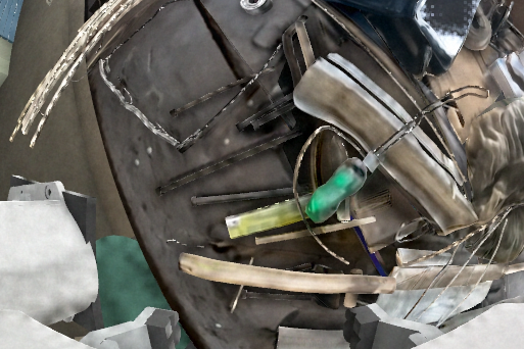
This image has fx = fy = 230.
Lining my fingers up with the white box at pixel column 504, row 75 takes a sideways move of 280 mm to the right.
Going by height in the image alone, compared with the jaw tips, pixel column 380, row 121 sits higher.
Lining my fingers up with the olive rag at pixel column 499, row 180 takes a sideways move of 240 mm to the right.
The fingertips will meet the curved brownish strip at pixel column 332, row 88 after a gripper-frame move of 53 mm to the right, 135 mm up and 58 mm forward.
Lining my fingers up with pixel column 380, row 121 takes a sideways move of 91 mm to the right.
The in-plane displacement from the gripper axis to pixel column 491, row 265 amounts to 252 mm to the right and 31 mm down.
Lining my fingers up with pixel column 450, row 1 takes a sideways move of 195 mm to the right.
